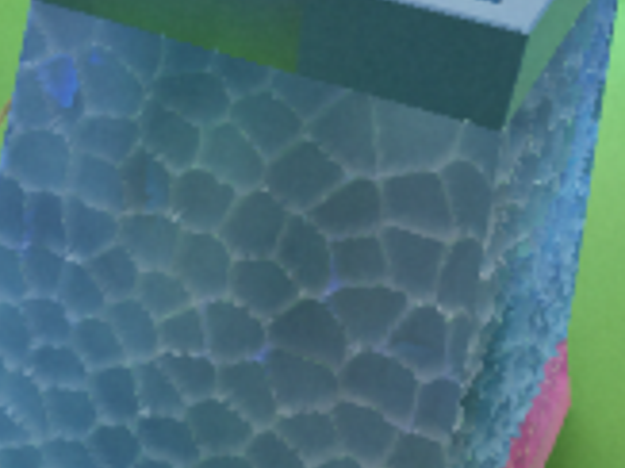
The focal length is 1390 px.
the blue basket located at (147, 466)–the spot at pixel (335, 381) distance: 5.2 cm
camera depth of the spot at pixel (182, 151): 25.8 cm
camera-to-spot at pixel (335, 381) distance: 26.5 cm
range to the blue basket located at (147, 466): 29.3 cm
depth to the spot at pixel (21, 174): 27.3 cm
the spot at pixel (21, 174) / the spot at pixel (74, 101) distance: 2.1 cm
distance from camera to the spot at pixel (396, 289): 24.8 cm
